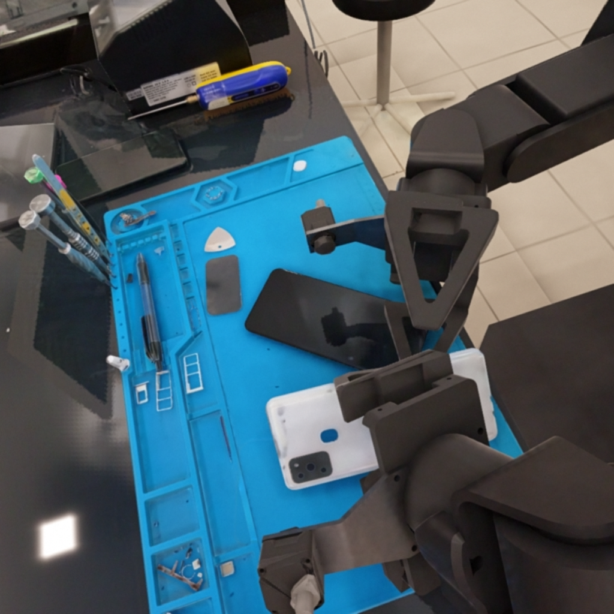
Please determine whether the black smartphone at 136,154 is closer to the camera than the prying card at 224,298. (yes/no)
no
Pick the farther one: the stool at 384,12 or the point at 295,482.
the stool at 384,12
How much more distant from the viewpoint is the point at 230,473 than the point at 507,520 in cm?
roughly 21.5 centimeters
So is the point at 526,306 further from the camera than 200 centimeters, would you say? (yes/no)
no
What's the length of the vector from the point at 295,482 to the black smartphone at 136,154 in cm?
roughly 44.6 centimeters
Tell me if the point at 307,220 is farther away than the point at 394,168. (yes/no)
no
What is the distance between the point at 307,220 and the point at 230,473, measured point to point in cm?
roughly 21.6 centimeters
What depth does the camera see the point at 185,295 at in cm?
roughly 47.8 centimeters
